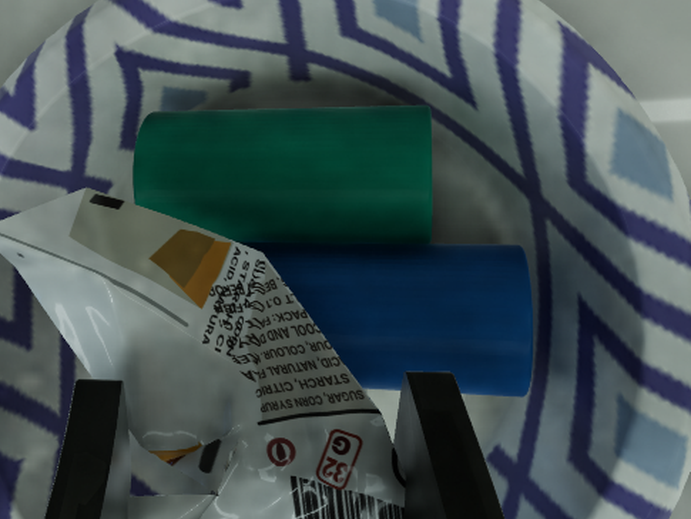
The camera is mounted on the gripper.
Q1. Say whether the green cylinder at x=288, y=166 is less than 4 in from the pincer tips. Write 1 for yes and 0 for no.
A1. 1

